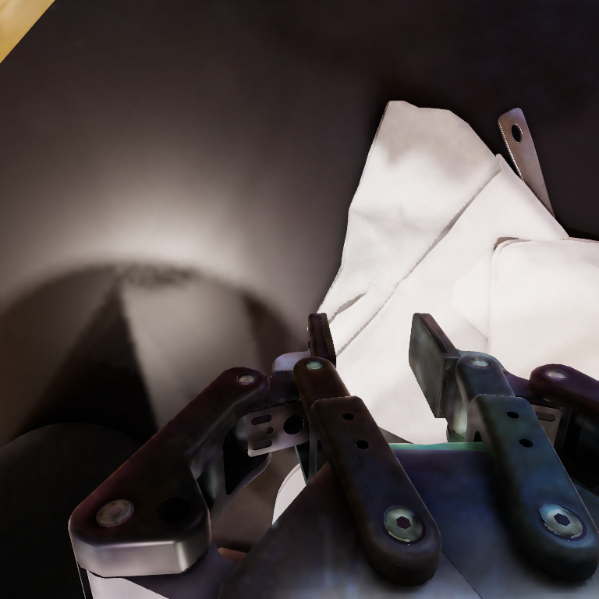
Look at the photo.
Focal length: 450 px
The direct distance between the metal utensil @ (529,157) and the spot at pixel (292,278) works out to 20 centimeters.
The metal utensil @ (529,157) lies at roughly 34 centimeters from the camera.
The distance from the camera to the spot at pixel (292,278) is 37 centimeters.
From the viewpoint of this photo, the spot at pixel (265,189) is 35 centimeters away.
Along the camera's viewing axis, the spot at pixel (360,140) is 34 centimeters out.
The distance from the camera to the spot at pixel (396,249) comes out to 34 centimeters.
